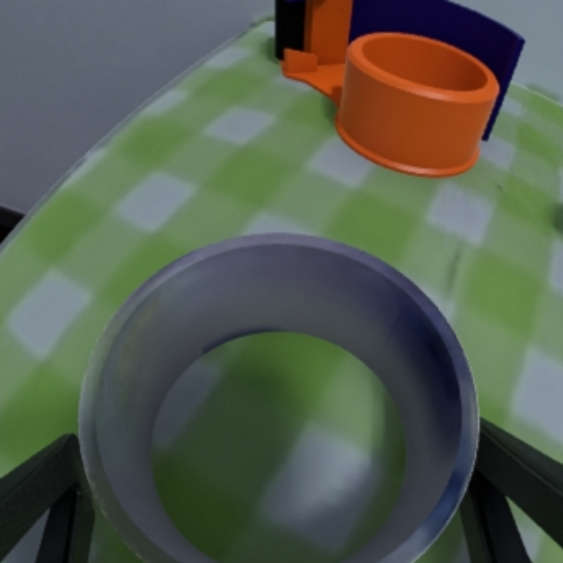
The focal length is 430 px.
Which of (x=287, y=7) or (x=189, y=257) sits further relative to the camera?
(x=287, y=7)

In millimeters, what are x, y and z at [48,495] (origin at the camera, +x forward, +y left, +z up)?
(71, 48, -42)

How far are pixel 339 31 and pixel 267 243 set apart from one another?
0.20 m

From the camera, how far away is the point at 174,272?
0.10m

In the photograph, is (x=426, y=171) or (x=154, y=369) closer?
(x=154, y=369)

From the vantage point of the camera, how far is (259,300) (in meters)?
0.12

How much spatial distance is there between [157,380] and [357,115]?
144 millimetres

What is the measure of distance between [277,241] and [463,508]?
8.0 centimetres

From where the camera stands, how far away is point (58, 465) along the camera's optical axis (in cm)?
7.8

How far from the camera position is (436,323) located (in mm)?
92

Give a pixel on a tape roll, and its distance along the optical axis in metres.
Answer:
[342, 288], 0.113 metres

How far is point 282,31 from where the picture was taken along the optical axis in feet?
0.77

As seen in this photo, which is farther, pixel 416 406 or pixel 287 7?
pixel 287 7

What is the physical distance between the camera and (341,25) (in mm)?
230

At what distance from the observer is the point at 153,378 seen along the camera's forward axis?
113mm

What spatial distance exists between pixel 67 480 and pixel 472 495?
0.305 feet

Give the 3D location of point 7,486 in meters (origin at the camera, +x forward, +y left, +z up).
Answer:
(0.062, 0.052, -0.036)

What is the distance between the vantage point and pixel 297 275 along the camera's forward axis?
11.4 centimetres
